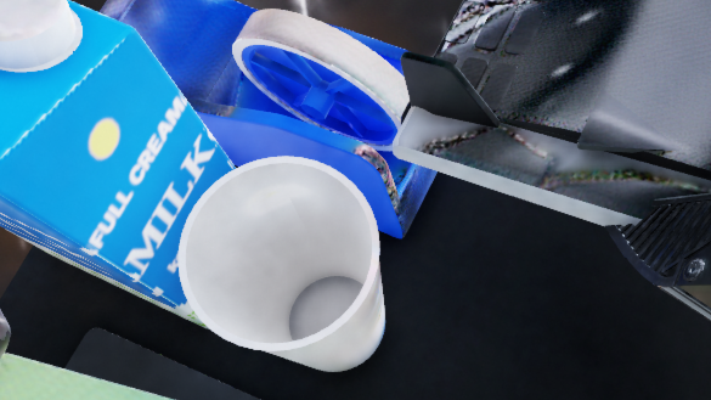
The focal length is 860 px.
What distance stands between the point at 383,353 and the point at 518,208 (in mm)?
97

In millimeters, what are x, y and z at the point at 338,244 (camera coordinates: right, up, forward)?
(-7, -19, 373)

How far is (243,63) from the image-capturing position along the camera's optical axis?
1.290ft

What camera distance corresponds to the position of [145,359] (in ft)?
1.368

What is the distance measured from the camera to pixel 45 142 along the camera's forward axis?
0.245m

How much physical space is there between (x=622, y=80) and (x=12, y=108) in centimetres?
16.3

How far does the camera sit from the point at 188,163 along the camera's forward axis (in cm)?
32.7

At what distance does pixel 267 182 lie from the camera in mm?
316

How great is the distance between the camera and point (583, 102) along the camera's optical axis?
0.745ft

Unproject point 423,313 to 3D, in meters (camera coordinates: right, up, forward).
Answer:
(0.033, -0.054, 0.410)

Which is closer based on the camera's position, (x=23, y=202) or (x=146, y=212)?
(x=23, y=202)

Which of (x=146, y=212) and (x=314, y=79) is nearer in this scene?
(x=146, y=212)

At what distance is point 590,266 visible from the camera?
40.7 centimetres

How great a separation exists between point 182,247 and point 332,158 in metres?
0.096

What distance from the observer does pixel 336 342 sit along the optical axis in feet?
1.012

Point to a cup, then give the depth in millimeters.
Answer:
(281,253), 372 millimeters

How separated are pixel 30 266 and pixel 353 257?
0.169 m

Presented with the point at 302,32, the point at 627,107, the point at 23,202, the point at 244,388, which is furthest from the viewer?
the point at 244,388
